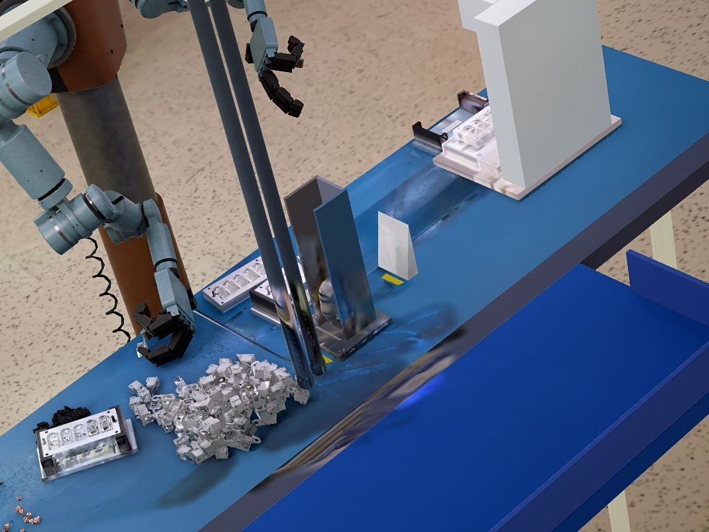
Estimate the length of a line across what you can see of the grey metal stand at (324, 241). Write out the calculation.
Actual size ~ 34.5 cm
Edges: (304, 183), (360, 344)
Apparent size = sqrt((360 - 304)**2 + (344 - 183)**2) = 170 px
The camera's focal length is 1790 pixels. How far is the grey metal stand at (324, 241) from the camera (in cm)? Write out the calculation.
Distance from the camera = focal length * actual size / apparent size = 1790 * 34.5 / 170 = 363.3 cm
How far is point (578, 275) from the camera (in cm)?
353.3
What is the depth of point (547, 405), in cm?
325.6
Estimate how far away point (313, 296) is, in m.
3.52
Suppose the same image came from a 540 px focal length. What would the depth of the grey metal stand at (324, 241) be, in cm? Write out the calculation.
Distance from the camera = focal length * actual size / apparent size = 540 * 34.5 / 170 = 109.6 cm
